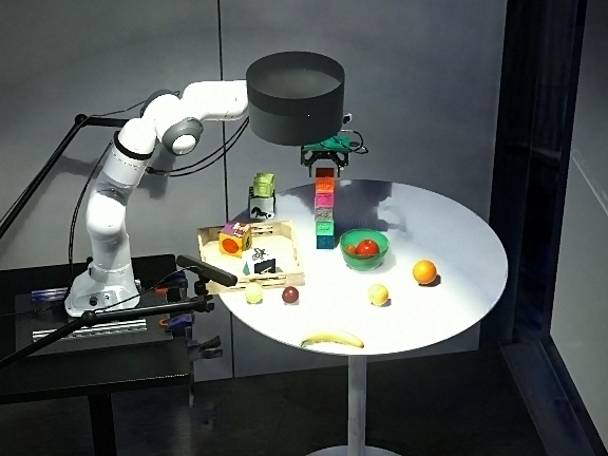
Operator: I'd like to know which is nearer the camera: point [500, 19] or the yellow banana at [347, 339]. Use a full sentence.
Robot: Between the yellow banana at [347, 339] and point [500, 19], the nearer to the camera turns out to be the yellow banana at [347, 339].
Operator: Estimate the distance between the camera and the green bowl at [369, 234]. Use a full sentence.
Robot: The green bowl at [369, 234] is at a depth of 4.52 m.
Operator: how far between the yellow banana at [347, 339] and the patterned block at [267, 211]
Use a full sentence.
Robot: The distance of the yellow banana at [347, 339] from the patterned block at [267, 211] is about 0.69 m.
